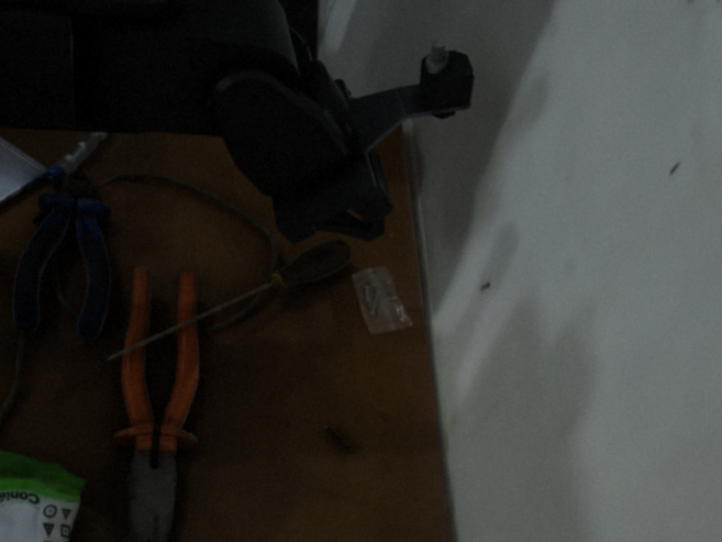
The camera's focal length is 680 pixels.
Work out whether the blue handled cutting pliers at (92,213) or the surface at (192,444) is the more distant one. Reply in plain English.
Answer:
The farther one is the blue handled cutting pliers at (92,213).
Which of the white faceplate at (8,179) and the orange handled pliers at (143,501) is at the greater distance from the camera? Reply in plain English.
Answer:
Looks like the white faceplate.
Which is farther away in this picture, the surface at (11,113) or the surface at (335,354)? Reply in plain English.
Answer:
The surface at (335,354), I'd say.
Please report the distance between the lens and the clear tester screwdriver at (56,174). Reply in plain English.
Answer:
51.4 centimeters, roughly.
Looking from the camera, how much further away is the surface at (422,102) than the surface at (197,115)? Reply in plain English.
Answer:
5.9 centimeters, approximately.
